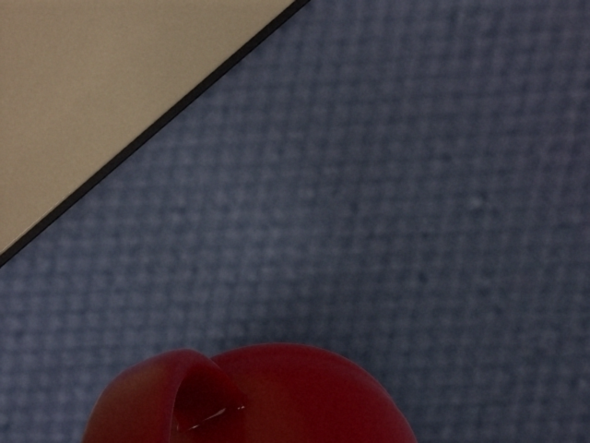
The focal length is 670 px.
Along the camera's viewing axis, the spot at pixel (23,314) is 179 mm out.
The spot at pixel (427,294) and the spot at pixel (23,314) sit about 107 mm from each other.
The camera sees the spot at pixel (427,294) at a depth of 175 mm.
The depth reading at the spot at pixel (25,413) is 180 mm.
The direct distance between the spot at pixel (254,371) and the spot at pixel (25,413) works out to 85 mm.
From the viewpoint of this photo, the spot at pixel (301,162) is 174 mm away.
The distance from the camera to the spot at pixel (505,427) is 176 mm.
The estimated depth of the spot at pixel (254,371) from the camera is 130 mm.
